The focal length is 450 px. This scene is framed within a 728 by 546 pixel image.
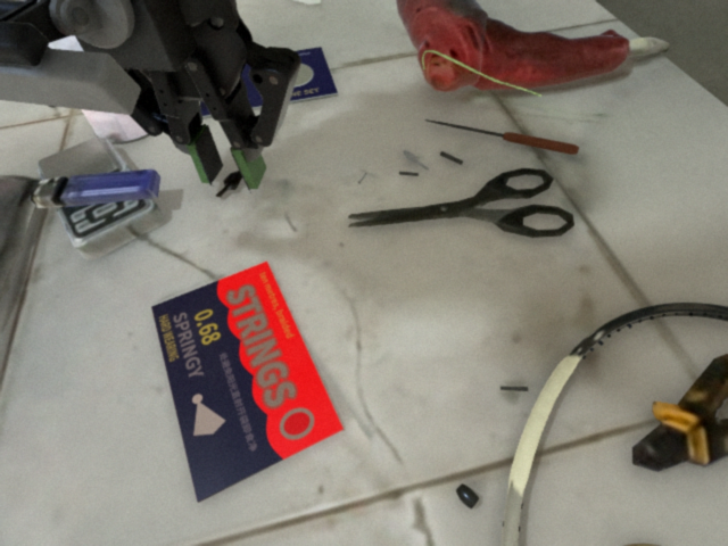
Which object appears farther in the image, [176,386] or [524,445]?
[176,386]

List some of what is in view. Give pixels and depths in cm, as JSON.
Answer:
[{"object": "blue lighter", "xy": [56, 191], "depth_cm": 32.8}, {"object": "black scissors", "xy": [498, 191], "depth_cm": 33.8}, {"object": "silver pocket scale", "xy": [117, 220], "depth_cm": 32.6}]

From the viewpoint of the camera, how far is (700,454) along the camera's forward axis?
0.713 feet

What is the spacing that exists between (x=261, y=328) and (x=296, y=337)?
24 millimetres

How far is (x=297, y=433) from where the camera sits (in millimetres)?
242

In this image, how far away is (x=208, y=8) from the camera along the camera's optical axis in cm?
23.0

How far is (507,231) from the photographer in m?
0.318

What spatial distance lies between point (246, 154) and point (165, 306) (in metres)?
0.119

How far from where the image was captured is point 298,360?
268 millimetres

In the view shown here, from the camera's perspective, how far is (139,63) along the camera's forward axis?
8.90 inches

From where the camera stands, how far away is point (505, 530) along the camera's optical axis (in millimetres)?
203

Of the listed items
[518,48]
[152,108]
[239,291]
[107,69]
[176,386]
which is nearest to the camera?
[107,69]

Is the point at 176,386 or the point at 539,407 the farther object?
the point at 176,386

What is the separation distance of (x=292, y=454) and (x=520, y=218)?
0.725ft

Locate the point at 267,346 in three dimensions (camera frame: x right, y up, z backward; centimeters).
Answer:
(-5.9, -4.5, -27.4)

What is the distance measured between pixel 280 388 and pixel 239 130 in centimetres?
16.9

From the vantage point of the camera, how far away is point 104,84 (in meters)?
0.166

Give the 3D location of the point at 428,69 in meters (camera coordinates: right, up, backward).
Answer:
(0.056, 0.177, -0.390)
